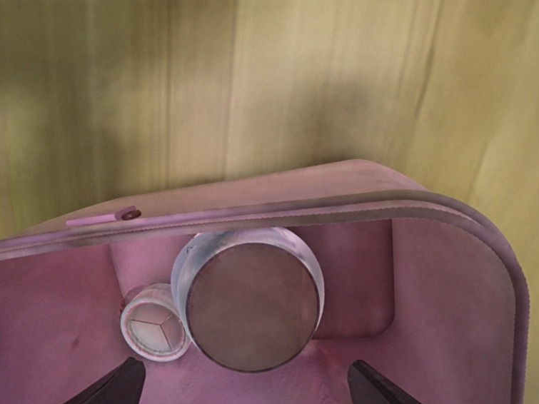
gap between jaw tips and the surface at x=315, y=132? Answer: approximately 11.8 centimetres
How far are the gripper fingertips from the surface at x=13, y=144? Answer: approximately 20.4 centimetres
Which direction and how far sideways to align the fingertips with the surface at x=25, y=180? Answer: left by 15.4 centimetres
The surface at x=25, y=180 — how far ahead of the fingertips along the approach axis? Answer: approximately 11.5 centimetres
